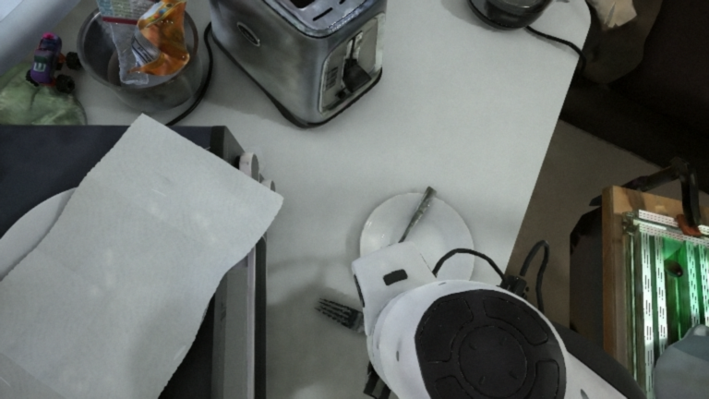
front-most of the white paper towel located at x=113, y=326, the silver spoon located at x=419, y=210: the white paper towel
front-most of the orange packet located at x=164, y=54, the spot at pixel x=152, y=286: the spot at pixel x=152, y=286
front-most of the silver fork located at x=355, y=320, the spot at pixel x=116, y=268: the spot at pixel x=116, y=268
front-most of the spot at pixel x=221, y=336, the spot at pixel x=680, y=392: the spot at pixel x=221, y=336
